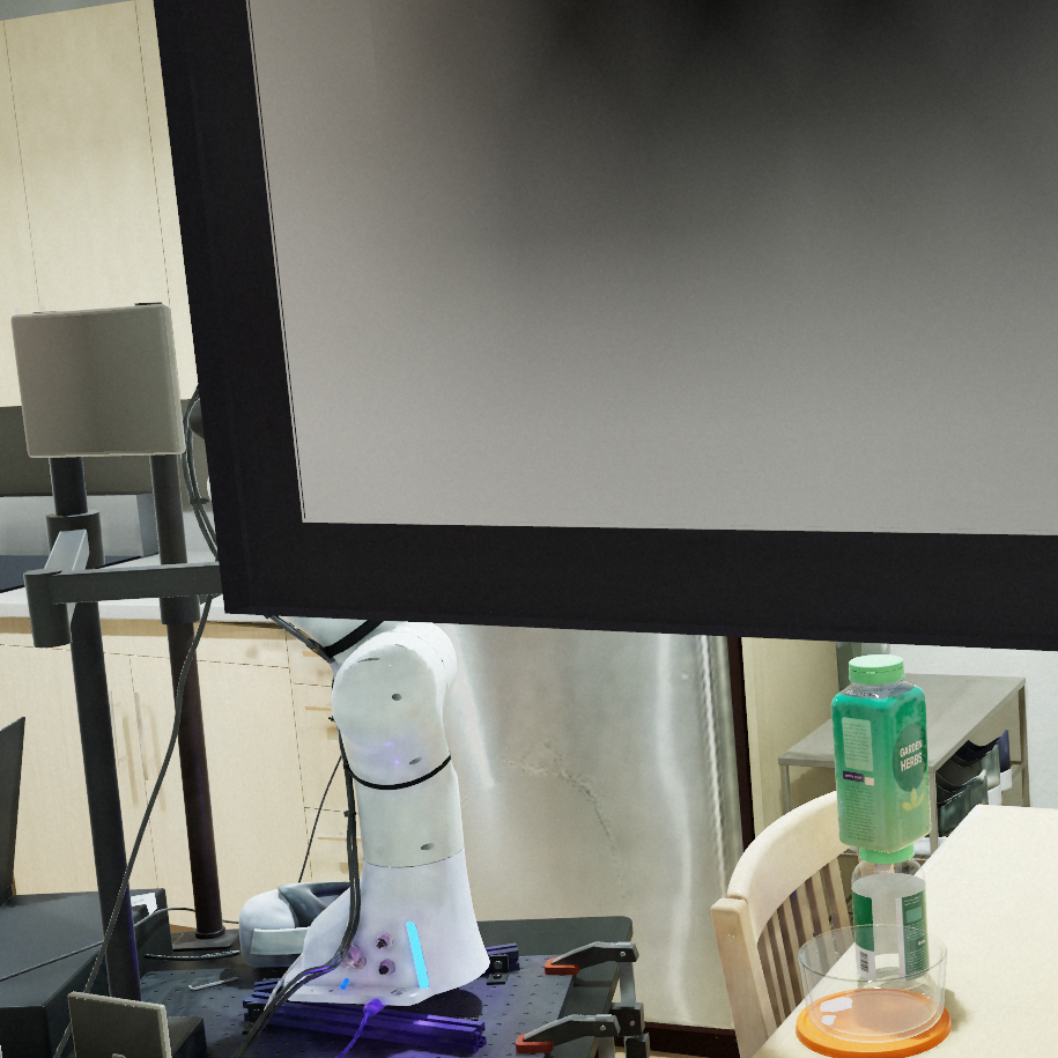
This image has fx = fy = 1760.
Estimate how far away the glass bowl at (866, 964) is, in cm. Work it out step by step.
Real span ≈ 14.3 cm
Edges: (802, 983), (945, 983)
Span in the image = 945 - 802 = 143 px
Depth = focal length · real span / span in the image = 1760 · 14.3 / 143 = 176.0 cm
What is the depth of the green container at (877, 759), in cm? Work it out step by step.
Real span ≈ 17.5 cm
Edges: (877, 684), (885, 851)
Span in the image = √((885 - 877)² + (851 - 684)²) = 167 px
Depth = focal length · real span / span in the image = 1760 · 17.5 / 167 = 184.4 cm
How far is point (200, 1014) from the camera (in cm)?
199.7
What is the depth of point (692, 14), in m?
0.73
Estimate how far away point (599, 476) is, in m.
0.79
